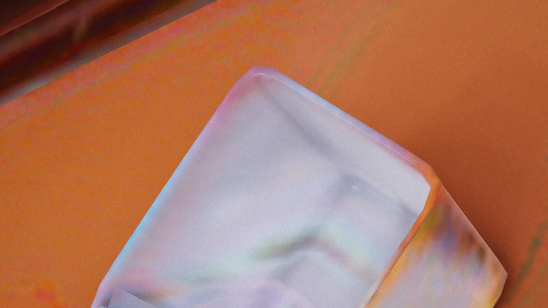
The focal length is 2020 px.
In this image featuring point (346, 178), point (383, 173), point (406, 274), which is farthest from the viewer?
point (346, 178)

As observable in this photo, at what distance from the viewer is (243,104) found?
0.541m

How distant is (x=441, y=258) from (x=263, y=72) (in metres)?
0.077

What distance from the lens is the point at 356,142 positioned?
1.703 ft

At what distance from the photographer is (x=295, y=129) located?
55.0 centimetres

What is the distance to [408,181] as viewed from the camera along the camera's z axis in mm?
512

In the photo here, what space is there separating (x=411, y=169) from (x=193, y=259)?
8.1cm

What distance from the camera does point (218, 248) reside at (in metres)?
0.551

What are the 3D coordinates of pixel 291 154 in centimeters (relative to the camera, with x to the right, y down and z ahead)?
(0.5, 0.0, 55.4)

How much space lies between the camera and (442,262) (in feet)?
1.619

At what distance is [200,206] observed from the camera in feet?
1.784

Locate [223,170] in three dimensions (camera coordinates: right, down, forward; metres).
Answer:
(-0.014, 0.004, 0.544)

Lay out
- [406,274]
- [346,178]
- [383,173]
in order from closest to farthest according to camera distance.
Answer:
[406,274] < [383,173] < [346,178]

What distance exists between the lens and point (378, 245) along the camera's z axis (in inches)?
21.60

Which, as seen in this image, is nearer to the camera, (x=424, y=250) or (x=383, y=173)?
(x=424, y=250)

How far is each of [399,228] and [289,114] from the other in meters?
0.043

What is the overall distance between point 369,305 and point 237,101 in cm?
8.4

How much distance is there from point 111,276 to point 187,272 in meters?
0.023

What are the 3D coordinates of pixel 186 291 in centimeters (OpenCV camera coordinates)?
(-2.4, 3.7, 55.0)

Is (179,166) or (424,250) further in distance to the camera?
(179,166)

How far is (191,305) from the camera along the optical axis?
1.812ft

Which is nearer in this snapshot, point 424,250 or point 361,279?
point 424,250
